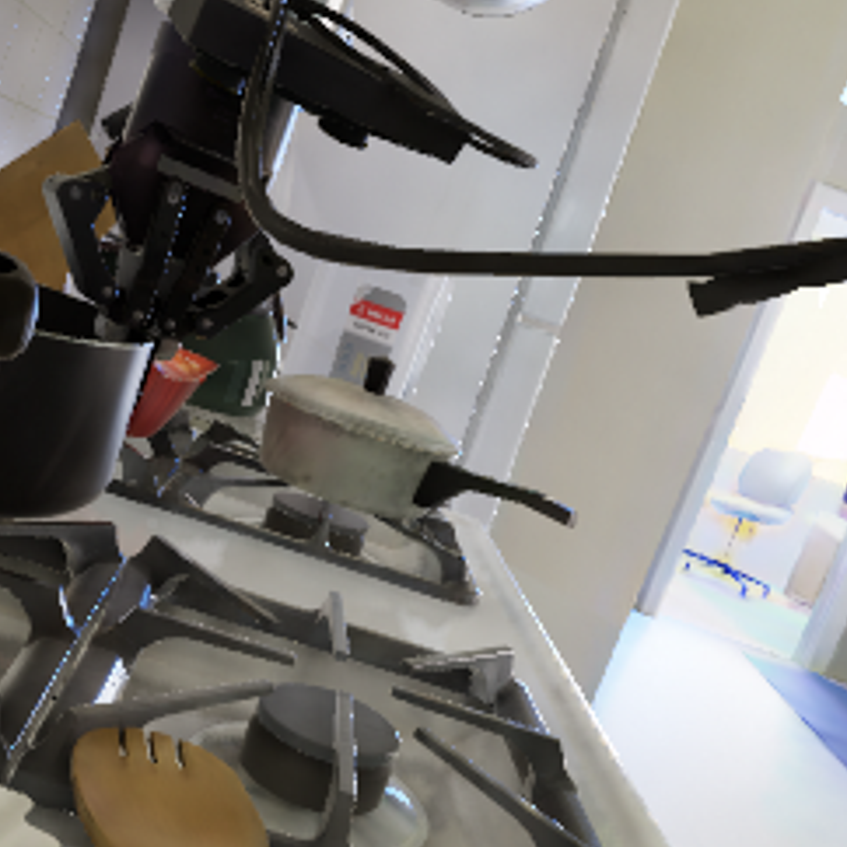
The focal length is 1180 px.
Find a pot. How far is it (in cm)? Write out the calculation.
Position in the image: (369, 477)
Edge pixels: (401, 517), (424, 448)
Size in the image = √((424 − 401)² + (517 − 448)²) = 73 px
Real size ≈ 5.5 cm
Depth = focal length × real size ÷ size in the image = 1180 × 5.5 ÷ 73 = 88.9 cm
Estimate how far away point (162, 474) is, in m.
0.85
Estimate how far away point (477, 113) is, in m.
1.80
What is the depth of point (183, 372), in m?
0.89
